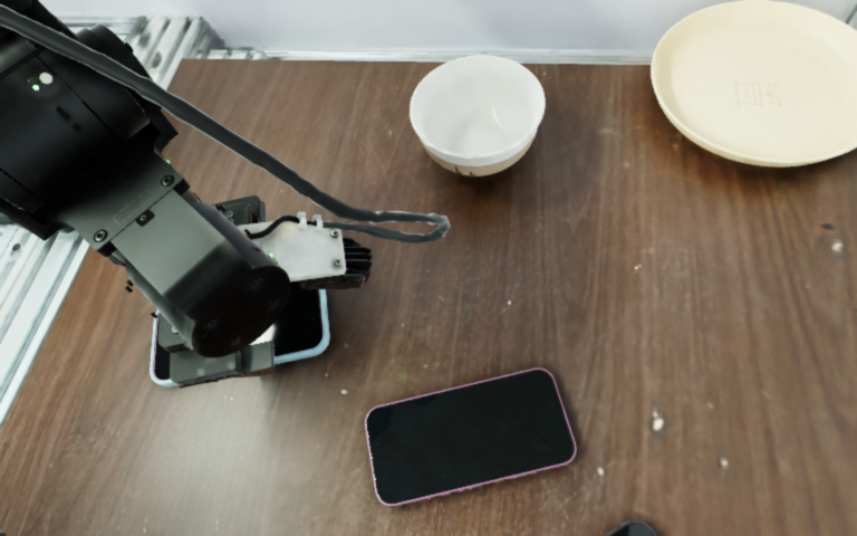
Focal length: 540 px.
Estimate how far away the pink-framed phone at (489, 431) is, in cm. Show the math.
Real size ≈ 14.7 cm
Edges: (370, 460), (565, 413)
Apparent size = sqrt((565 - 370)^2 + (460 - 413)^2) = 201 px
Depth = focal length * real size / apparent size = 540 * 14.7 / 201 = 39.5 cm
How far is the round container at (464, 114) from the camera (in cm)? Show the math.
Real size ≈ 11.7 cm
Edges: (421, 142), (539, 83)
Apparent size = sqrt((539 - 421)^2 + (142 - 83)^2) = 132 px
Depth = focal length * real size / apparent size = 540 * 11.7 / 132 = 47.9 cm
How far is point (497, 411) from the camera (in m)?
0.400
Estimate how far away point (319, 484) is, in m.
0.402
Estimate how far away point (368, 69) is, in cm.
59.5
